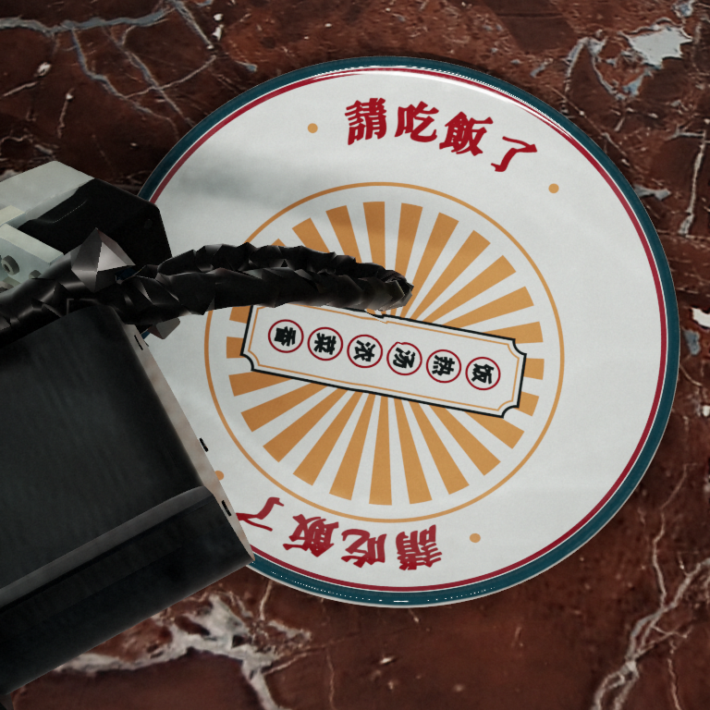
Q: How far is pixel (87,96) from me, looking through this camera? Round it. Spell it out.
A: eighteen inches
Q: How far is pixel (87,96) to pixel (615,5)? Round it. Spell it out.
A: seven inches
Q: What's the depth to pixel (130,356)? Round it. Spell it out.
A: ten inches
